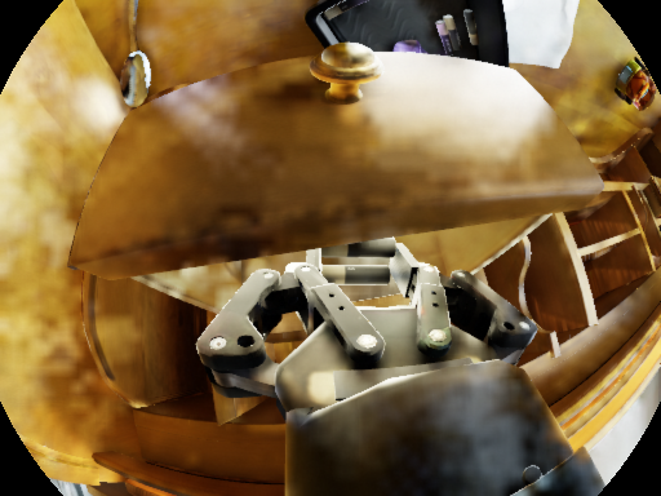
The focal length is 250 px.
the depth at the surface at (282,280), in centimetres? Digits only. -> 12.3
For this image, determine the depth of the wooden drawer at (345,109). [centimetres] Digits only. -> 6.6
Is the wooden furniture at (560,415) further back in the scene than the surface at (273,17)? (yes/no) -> no
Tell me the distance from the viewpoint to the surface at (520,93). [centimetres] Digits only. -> 7.4
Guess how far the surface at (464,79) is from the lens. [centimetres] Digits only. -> 7.5
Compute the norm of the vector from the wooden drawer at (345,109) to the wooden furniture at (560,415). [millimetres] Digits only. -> 204
